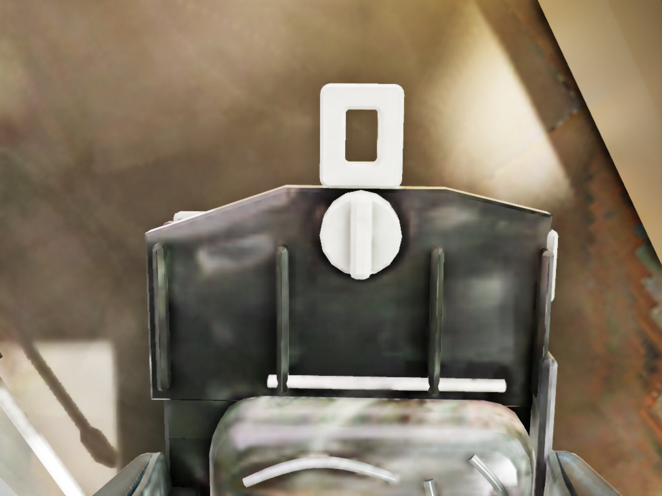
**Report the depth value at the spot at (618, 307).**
around 0.151 metres

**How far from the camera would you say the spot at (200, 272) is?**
around 0.095 metres

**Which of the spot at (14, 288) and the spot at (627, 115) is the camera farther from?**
the spot at (14, 288)

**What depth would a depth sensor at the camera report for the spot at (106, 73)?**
around 0.147 metres

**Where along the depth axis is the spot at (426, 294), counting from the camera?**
around 0.095 metres

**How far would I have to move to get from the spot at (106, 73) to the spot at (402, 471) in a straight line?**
around 0.097 metres

